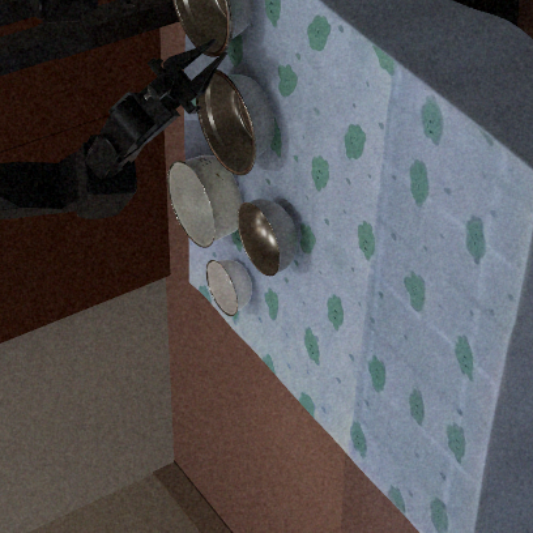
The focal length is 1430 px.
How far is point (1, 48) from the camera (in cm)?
260.8
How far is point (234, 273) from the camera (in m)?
2.53
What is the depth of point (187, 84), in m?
2.19
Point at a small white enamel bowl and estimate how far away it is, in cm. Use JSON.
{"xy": [227, 276], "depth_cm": 261.1}
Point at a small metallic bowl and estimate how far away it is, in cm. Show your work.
Pixel: (261, 229)
Edges: (257, 200), (281, 271)
Apparent size = √((281 - 257)² + (271 - 200)²) = 75 px
Physical size ≈ 12.3 cm
Distance = focal length · physical size / apparent size = 1430 · 12.3 / 75 = 234.5 cm
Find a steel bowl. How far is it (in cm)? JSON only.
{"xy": [244, 135], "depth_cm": 237.6}
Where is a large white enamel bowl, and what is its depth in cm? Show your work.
Pixel: (217, 196)
Edges: (186, 160), (224, 236)
Apparent size = √((224 - 186)² + (236 - 160)²) = 85 px
Physical size ≈ 14.7 cm
Distance = focal length · physical size / apparent size = 1430 · 14.7 / 85 = 247.3 cm
